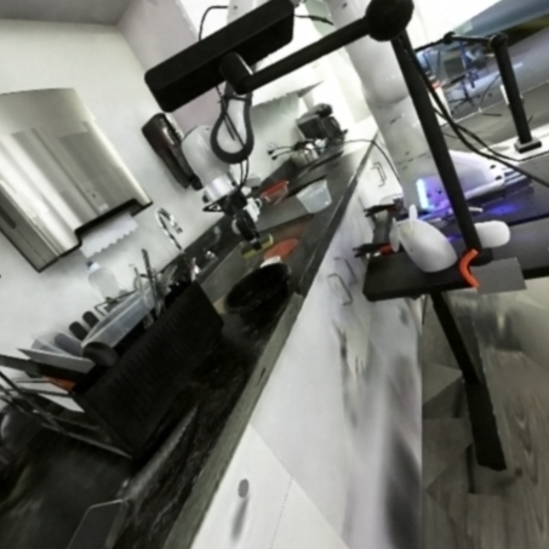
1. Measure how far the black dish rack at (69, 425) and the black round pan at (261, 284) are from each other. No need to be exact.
Roughly 20 in in a straight line.
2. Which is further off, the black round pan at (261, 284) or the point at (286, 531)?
It would be the black round pan at (261, 284).
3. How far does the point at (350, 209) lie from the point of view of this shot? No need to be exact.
Close to 43 in.
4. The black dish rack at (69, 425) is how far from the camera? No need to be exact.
24 in.
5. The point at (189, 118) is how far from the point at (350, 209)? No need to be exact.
About 33 in, straight-line.
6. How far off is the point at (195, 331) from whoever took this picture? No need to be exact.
Looks like 20 in.
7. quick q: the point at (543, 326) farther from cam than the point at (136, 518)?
yes
